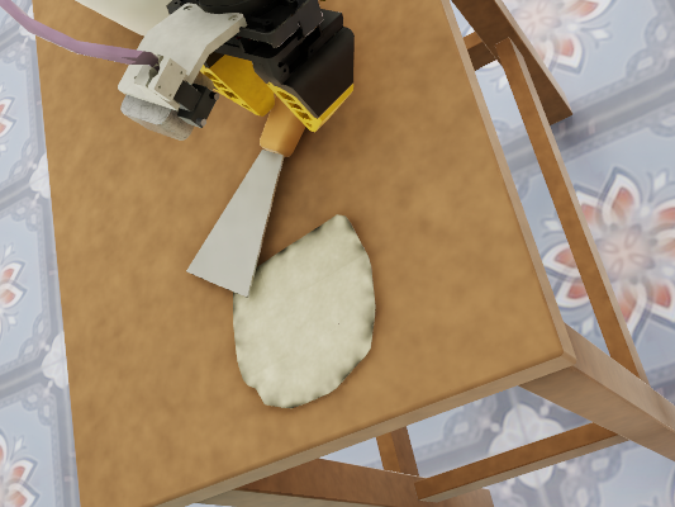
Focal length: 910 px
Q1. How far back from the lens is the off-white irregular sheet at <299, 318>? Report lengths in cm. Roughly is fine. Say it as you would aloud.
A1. Fifty-nine centimetres

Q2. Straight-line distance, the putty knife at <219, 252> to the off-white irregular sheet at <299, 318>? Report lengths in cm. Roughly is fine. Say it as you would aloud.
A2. Eight centimetres

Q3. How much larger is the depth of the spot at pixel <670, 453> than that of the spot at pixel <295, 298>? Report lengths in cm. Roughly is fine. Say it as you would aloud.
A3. Forty-three centimetres

